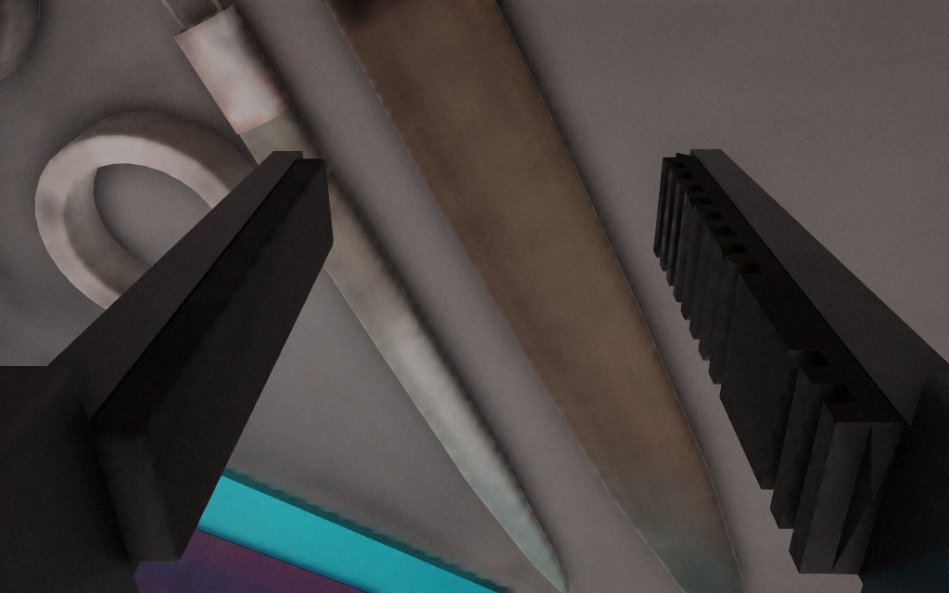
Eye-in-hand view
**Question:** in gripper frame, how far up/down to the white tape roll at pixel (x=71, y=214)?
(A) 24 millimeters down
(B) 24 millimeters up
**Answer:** (A) 24 millimeters down

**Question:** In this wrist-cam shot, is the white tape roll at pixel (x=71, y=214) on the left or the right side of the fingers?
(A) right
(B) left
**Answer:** (B) left

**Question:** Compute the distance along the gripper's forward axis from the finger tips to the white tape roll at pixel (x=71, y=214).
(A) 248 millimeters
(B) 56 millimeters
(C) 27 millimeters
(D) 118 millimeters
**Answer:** (B) 56 millimeters

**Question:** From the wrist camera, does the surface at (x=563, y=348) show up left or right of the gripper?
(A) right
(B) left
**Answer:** (A) right

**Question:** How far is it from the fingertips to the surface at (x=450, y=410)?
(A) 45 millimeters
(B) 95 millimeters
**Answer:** (B) 95 millimeters

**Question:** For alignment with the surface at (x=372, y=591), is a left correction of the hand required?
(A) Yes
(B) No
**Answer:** (A) Yes

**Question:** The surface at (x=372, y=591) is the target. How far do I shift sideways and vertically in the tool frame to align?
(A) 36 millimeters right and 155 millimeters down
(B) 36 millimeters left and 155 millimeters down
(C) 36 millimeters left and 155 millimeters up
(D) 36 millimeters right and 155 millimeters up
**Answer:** (B) 36 millimeters left and 155 millimeters down

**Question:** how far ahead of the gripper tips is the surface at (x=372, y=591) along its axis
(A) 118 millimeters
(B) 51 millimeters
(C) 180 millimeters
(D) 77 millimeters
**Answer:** (D) 77 millimeters

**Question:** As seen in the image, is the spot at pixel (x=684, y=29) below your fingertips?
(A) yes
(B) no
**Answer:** (B) no

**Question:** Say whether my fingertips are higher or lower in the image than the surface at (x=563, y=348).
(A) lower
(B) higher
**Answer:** (B) higher

